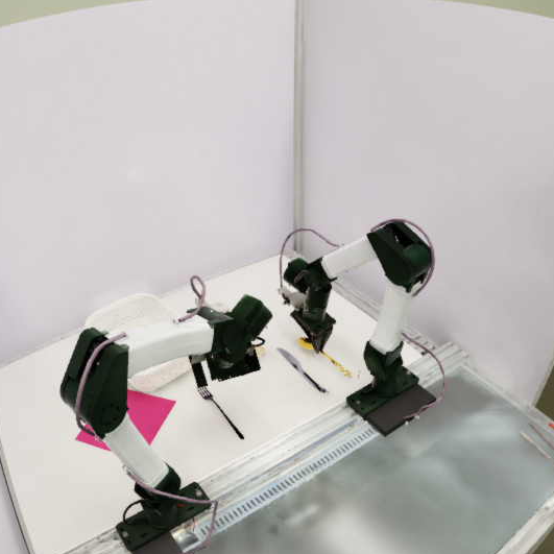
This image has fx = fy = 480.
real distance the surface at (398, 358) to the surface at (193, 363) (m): 0.490
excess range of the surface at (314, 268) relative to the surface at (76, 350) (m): 0.461
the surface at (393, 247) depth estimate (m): 0.916
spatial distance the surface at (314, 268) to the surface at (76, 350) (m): 0.607
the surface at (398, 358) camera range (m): 1.125
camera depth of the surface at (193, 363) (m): 0.957
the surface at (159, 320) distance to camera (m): 1.415
